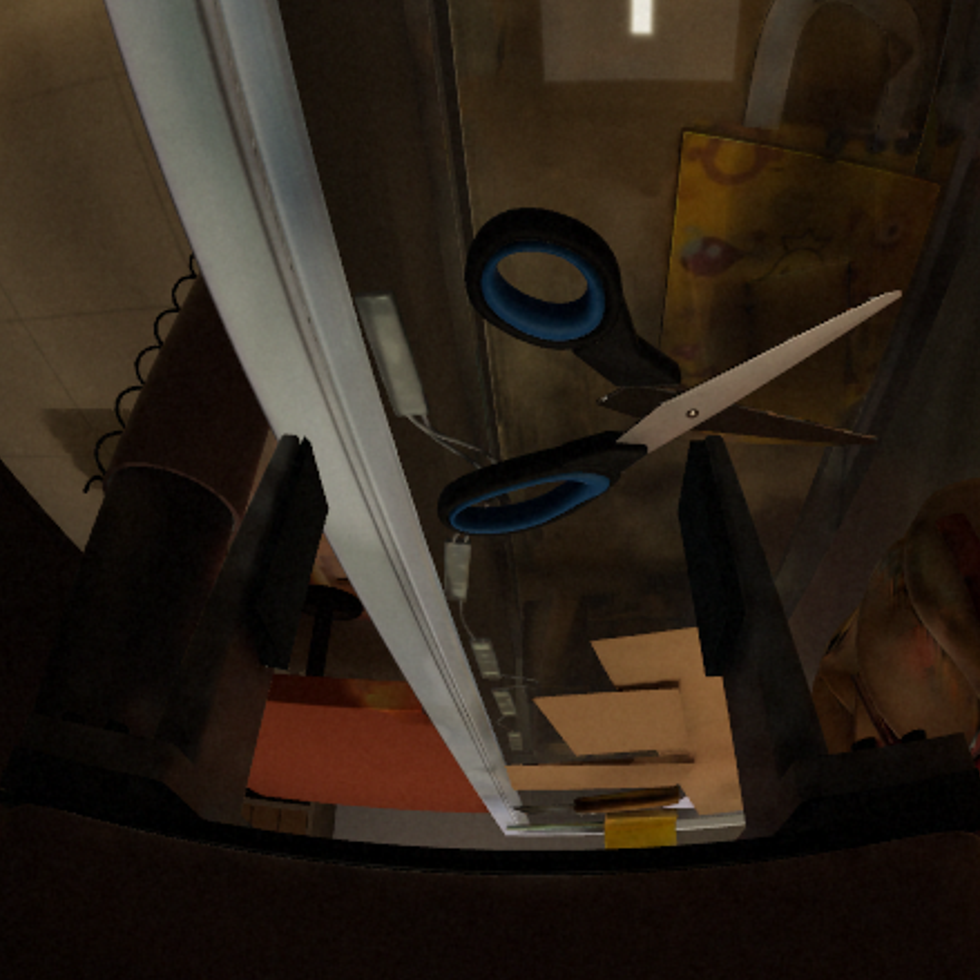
- how far left-right is the spot at pixel (891, 711) relative to the hand
[inches]
- Right by 6.8 in.
- Teleop check — nudging the hand 0.53 in forward, would it still be short of the spot at pixel (891, 711)?
- Yep.
